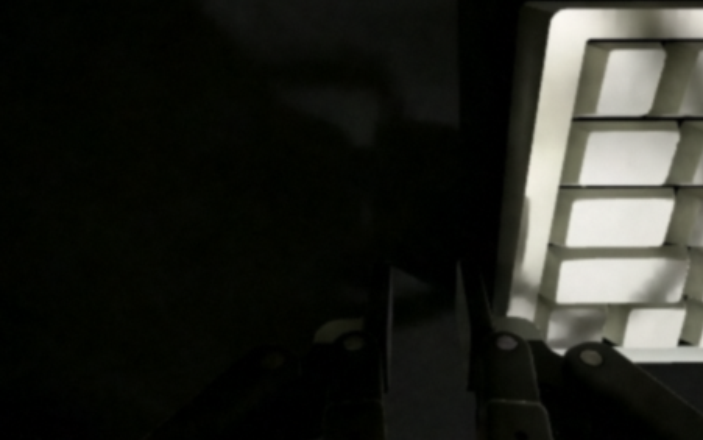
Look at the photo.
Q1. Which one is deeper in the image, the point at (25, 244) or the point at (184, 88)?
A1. The point at (25, 244)

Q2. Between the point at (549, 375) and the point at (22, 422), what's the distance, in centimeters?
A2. 21.2 centimeters

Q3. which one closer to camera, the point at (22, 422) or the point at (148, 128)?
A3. The point at (148, 128)

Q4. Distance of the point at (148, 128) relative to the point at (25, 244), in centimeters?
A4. 6.3 centimeters

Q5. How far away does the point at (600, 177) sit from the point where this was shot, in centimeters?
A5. 11.6 centimeters

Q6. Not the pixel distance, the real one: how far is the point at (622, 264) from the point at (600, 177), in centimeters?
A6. 3.1 centimeters

